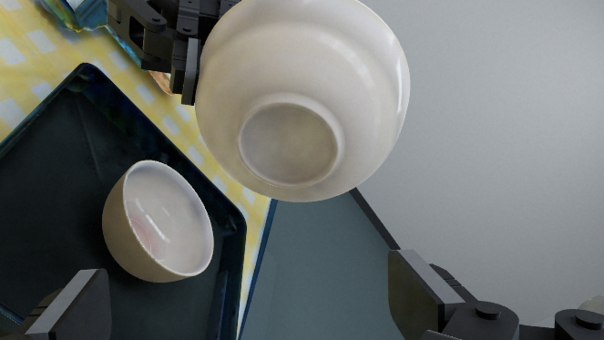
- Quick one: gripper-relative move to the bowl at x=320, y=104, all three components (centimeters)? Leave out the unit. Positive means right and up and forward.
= [+3.1, +5.3, +5.5]
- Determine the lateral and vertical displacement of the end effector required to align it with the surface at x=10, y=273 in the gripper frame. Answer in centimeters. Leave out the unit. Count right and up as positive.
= [-17.0, -7.4]
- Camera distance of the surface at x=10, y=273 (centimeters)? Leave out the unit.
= 32.7
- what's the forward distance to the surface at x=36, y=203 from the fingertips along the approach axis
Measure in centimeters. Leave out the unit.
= 24.2
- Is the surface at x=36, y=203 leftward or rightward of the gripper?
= left
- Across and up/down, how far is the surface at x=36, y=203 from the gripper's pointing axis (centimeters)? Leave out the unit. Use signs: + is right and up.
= [-17.4, -3.8]
